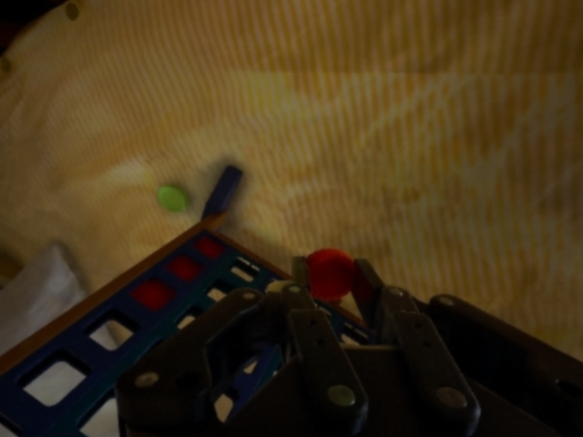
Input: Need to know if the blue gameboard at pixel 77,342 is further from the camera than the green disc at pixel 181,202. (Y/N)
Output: N
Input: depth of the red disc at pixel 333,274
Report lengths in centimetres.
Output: 16.8 centimetres, roughly.
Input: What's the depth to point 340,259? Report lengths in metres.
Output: It's 0.163 metres away.
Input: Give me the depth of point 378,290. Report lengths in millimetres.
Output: Somewhere near 133 millimetres.
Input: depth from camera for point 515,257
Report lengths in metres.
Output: Its depth is about 0.216 metres.
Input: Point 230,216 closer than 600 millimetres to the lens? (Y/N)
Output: Y
